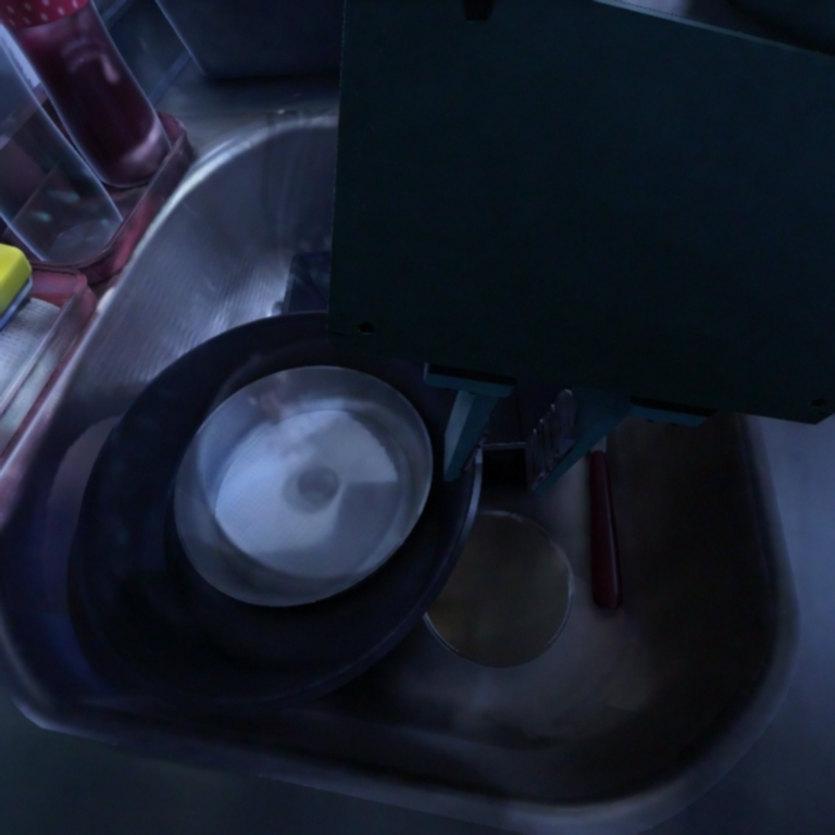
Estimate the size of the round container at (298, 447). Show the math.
Physical size ≈ 13.7 cm
Opposite edges: (176, 486), (430, 486)
Size in pixels = 430 − 176 = 254 px
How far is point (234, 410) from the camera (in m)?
0.317
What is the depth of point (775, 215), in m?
0.103
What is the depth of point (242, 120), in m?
0.412
